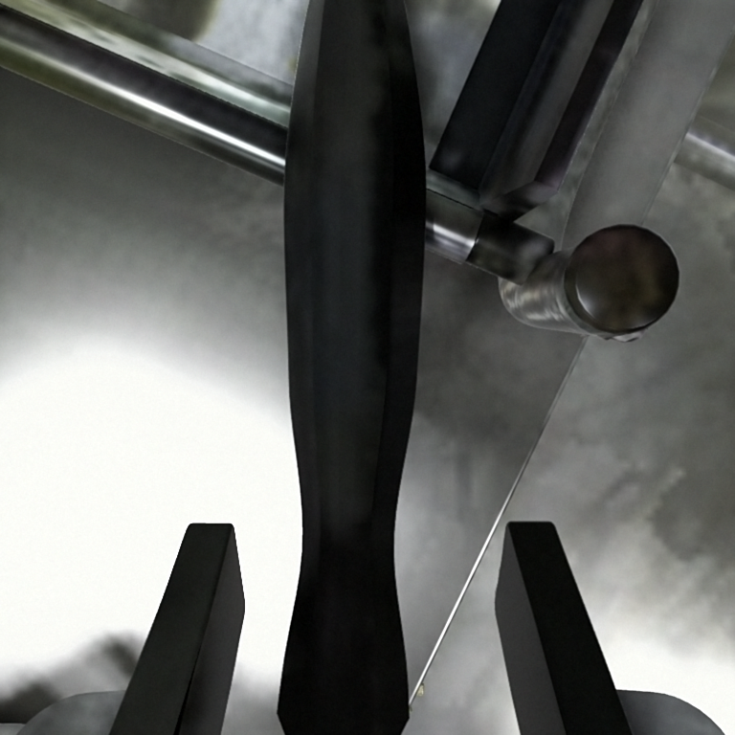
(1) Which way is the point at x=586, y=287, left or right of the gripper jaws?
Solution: right
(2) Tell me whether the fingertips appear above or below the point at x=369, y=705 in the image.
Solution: above
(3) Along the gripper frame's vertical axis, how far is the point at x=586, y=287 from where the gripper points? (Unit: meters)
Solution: up by 0.045
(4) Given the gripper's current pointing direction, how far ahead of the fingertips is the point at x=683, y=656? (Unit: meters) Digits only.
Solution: 0.155
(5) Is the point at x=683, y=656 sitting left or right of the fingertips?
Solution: right
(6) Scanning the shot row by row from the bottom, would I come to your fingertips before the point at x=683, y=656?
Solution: no
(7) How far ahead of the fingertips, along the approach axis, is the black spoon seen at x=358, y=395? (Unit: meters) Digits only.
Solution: 0.011
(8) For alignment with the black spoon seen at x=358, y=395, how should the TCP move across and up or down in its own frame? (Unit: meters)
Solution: left by 0.002 / up by 0.025
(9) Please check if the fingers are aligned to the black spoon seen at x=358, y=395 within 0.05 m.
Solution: yes
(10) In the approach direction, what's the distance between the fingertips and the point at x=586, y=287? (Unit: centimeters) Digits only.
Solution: 0.9
